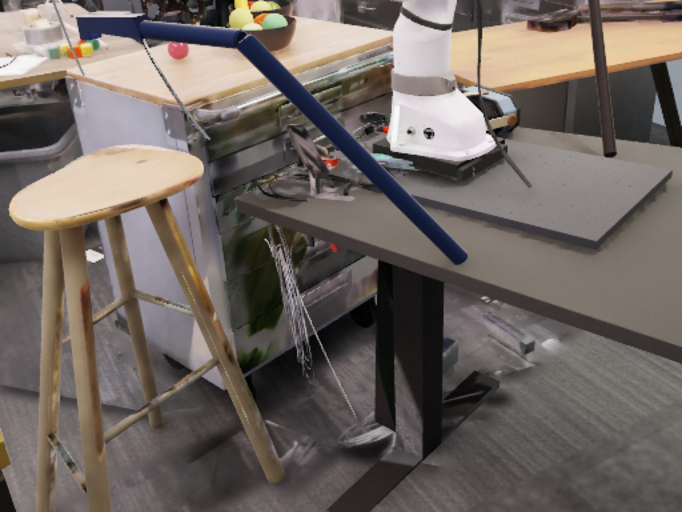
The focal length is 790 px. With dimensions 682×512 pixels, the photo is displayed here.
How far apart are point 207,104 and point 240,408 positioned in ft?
2.175

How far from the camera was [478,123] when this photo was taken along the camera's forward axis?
1.514 meters

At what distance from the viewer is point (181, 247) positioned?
61.02 inches

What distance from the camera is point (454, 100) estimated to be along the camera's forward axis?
150.7 centimetres

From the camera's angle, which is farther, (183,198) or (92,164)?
(183,198)

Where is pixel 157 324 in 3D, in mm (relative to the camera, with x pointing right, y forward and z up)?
(-475, 2050, -178)

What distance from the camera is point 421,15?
1481 mm

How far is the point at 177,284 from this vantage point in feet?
6.214

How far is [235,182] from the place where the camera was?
174.7cm

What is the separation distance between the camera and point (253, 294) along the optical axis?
6.223 ft

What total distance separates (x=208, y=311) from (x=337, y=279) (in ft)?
1.844

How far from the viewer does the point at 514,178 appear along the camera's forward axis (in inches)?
58.81

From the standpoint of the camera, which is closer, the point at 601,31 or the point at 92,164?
the point at 92,164

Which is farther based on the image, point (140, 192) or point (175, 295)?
point (175, 295)

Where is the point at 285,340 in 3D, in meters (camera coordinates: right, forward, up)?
(-0.143, 2.037, -0.218)

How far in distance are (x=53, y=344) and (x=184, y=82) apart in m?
0.622

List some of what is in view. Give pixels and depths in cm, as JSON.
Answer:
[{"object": "wooden stool", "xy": [73, 206], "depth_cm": 133.7}]

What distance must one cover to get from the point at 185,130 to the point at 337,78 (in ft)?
1.304
